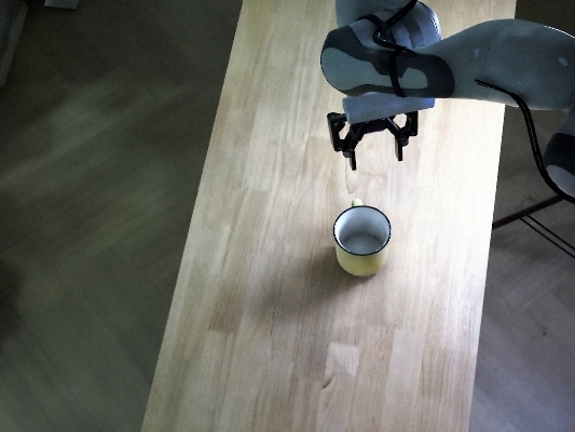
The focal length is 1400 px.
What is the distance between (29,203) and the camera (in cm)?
327.1

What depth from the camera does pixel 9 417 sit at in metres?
2.994

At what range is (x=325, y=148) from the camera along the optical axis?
2.491m

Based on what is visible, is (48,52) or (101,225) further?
(48,52)

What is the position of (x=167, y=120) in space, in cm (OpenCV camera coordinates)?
(-29.0, -23.1, 337.9)

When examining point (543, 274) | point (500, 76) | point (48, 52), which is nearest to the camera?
point (500, 76)

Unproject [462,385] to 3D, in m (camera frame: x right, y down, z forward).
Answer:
(0.281, 0.271, 2.246)

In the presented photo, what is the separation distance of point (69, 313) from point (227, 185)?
0.808 m

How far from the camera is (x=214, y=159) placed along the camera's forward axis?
2.488m

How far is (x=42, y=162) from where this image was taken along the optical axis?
3329 millimetres

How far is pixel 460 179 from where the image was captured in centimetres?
244.6

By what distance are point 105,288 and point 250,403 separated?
980 millimetres

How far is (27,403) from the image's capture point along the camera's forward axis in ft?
9.874

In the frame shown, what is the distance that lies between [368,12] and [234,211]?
540 mm

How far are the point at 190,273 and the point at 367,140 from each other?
40.5 centimetres

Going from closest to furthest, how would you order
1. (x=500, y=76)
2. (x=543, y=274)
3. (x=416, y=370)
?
(x=500, y=76), (x=416, y=370), (x=543, y=274)

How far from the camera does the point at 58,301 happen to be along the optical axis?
10.283 feet

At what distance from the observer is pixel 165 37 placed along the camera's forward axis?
3.510 m

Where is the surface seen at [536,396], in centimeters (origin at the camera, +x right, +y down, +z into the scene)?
(53.1, 38.5, 297.6)

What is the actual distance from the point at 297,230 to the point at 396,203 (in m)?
0.180

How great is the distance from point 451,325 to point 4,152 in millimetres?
1450

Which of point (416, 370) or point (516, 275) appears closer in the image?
point (416, 370)

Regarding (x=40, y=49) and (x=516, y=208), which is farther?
(x=40, y=49)
